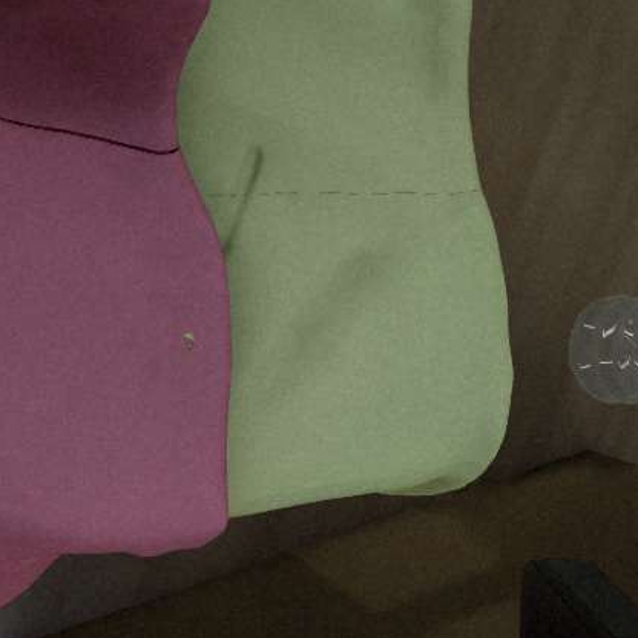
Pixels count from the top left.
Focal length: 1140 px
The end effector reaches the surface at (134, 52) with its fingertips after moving 0 inches left, 3 inches up and 2 inches forward.
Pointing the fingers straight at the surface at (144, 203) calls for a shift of 0 inches left and 2 inches up.
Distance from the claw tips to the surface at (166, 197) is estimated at 3 inches.
